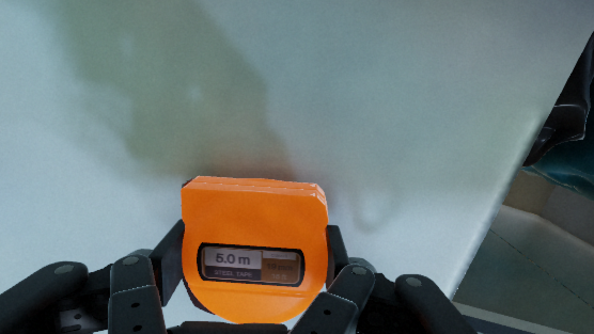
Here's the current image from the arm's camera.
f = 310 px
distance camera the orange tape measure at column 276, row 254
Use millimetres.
135 mm
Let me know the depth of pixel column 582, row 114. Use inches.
10.8 in
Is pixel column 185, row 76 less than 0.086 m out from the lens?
no
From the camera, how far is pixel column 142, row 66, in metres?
0.156 m
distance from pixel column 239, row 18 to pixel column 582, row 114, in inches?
12.3 in
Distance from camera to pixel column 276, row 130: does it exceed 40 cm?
no
